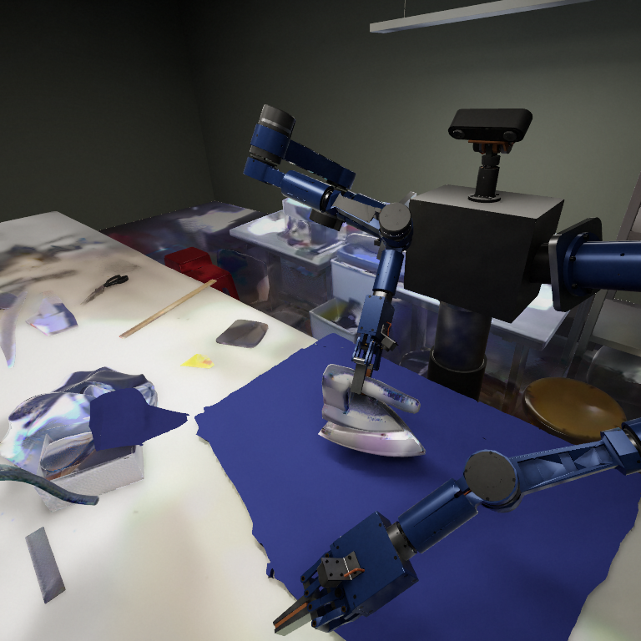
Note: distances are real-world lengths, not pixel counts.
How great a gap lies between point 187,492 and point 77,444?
264mm

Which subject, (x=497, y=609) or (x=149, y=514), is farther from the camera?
(x=149, y=514)

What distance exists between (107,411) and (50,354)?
1.915 ft

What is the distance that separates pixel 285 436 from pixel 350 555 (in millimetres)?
439

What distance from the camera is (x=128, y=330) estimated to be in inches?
53.46

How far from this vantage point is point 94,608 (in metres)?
0.63

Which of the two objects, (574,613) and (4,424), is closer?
(574,613)

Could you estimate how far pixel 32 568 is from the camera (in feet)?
2.25

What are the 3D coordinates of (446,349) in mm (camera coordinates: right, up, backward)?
(347, -79, -1060)

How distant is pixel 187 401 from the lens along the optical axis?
3.420ft

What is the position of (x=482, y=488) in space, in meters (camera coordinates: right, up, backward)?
(0.199, -0.206, -0.472)

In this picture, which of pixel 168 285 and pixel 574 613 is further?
pixel 168 285

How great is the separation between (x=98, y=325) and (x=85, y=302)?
24.0 centimetres

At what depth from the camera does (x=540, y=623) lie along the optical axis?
1.892ft

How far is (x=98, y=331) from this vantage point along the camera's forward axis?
4.522 ft

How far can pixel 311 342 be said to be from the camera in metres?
1.25

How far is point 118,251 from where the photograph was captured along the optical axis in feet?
6.87

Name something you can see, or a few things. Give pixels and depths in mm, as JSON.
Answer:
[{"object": "wooden ruler", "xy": [182, 300], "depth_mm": 1536}]
